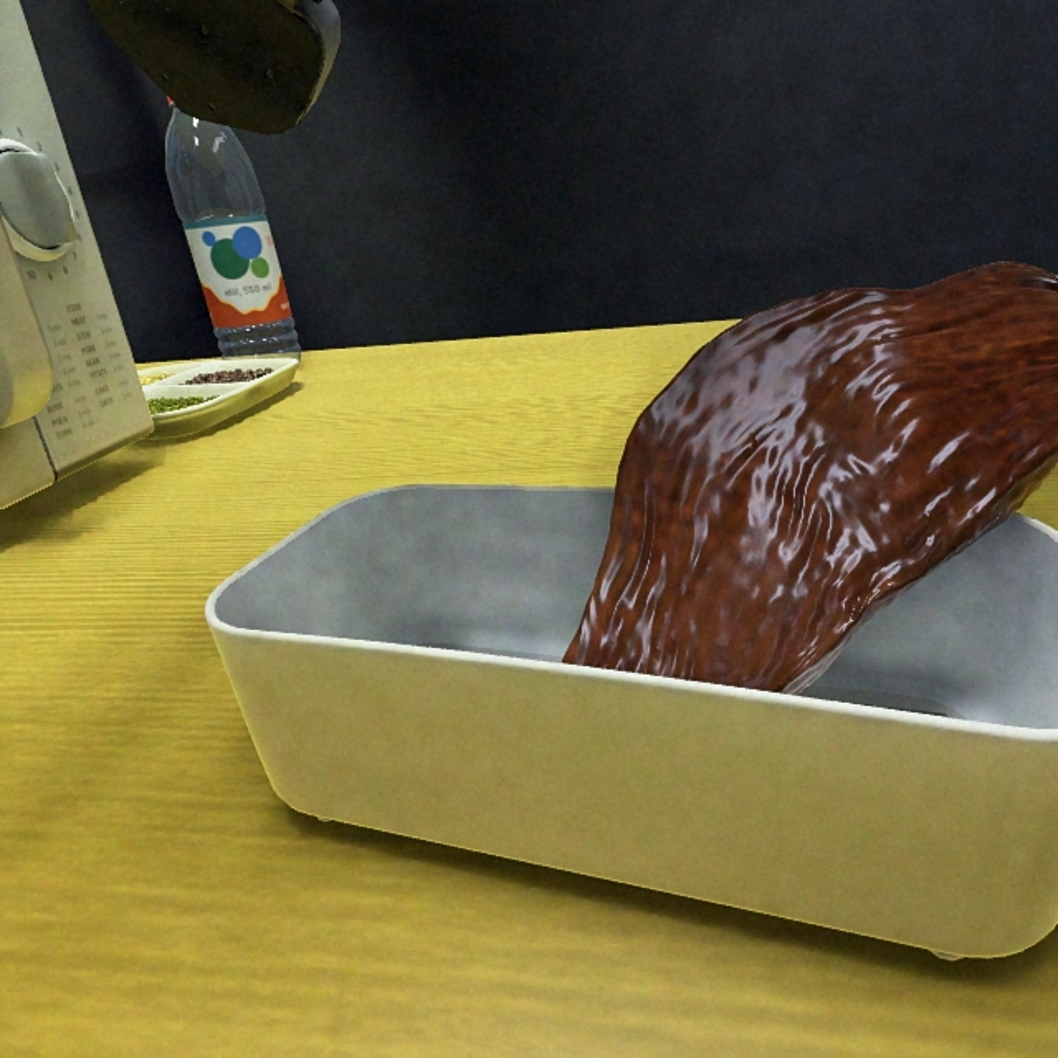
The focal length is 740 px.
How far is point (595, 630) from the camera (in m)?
0.142
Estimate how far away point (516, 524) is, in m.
0.183
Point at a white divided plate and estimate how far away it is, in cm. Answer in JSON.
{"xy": [205, 414], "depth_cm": 45.7}
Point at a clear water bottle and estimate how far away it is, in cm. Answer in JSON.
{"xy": [263, 314], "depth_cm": 59.2}
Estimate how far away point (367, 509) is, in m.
0.189
